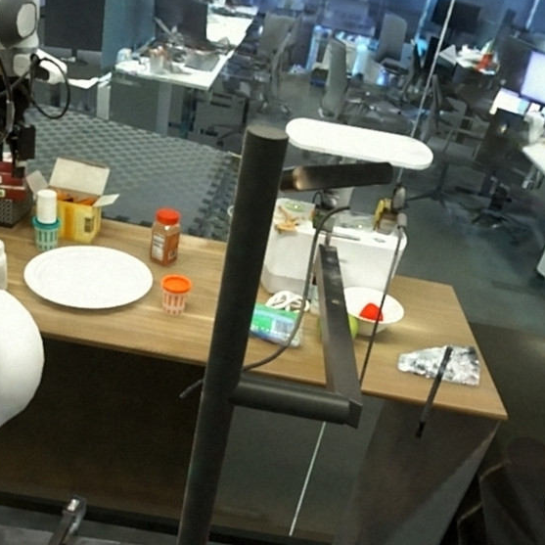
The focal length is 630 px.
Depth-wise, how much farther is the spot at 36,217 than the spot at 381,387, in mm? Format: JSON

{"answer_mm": 186}

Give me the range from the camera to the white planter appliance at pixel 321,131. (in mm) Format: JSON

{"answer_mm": 1150}

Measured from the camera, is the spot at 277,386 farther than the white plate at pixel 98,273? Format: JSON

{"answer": false}

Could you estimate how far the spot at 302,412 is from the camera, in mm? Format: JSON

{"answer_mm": 486}

